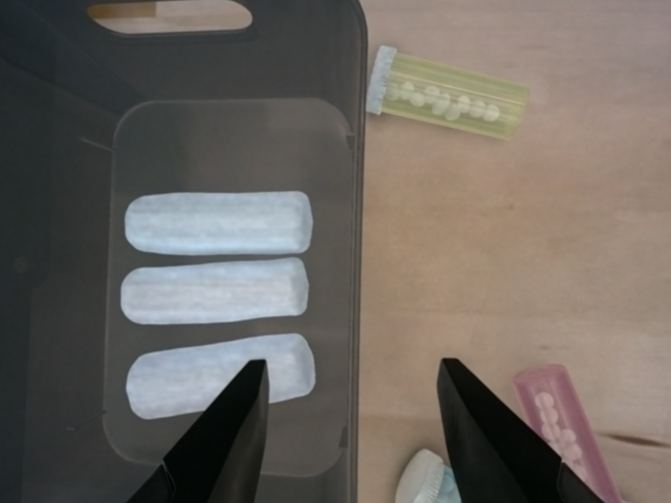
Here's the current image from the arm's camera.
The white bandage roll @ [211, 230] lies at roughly 18 cm from the camera.
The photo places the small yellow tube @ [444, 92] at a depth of 17 cm.
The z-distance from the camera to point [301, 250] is 18 cm.
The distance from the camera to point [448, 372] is 10 cm.
